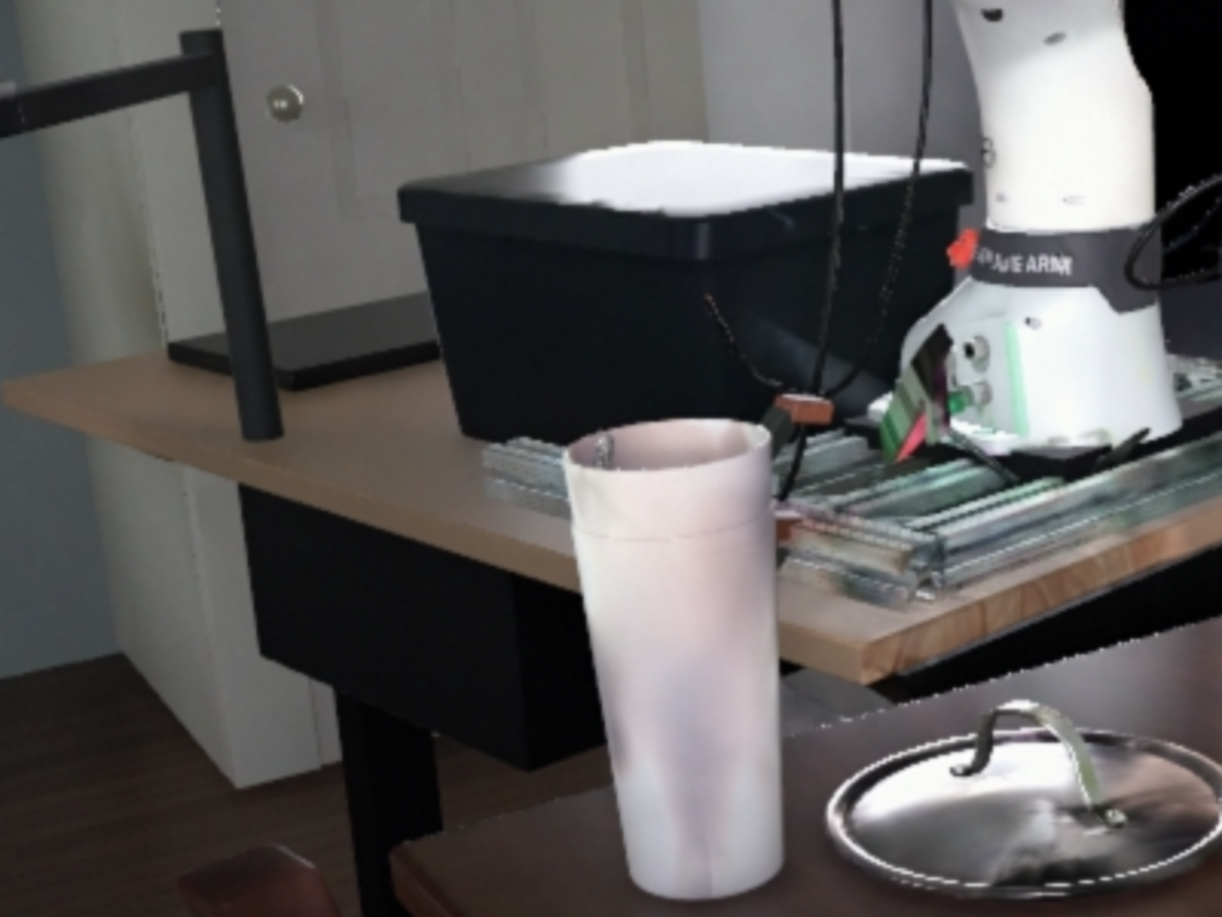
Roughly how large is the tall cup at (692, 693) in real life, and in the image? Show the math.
Physical size ≈ 21.1 cm
Edges: (662, 422), (715, 898)
Apparent size = √((715 - 662)² + (898 - 422)²) = 479 px
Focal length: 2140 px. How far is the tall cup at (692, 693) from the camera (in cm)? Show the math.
Depth = focal length · physical size / apparent size = 2140 · 21.1 / 479 = 94.3 cm
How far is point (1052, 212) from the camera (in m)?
1.369
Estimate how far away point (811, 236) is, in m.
1.492
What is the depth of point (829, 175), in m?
1.591
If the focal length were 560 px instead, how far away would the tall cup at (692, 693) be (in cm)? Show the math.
Depth = focal length · physical size / apparent size = 560 · 21.1 / 479 = 24.7 cm
